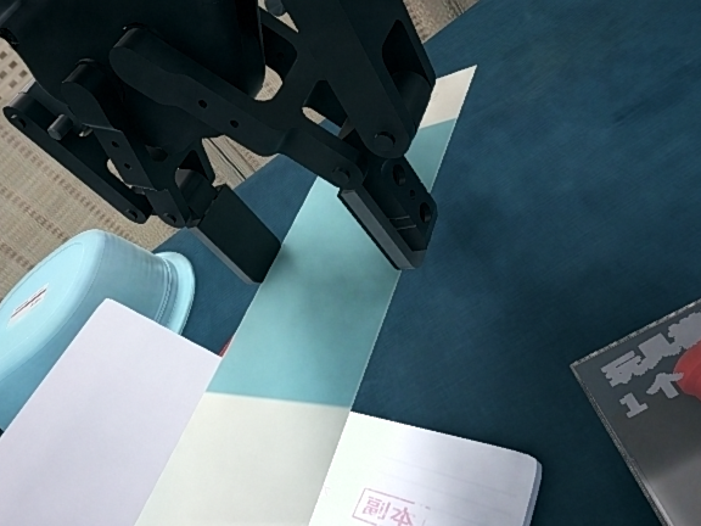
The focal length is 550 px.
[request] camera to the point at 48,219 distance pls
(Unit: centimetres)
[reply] 81.1
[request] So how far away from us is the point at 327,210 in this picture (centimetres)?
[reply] 22.6
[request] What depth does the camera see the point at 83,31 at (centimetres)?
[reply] 13.6
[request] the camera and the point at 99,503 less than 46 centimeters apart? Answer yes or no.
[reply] Yes
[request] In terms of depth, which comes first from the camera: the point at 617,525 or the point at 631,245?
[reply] point at 617,525
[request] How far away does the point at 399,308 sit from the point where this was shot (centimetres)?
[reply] 35.5
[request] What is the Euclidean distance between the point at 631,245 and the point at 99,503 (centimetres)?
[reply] 31.6
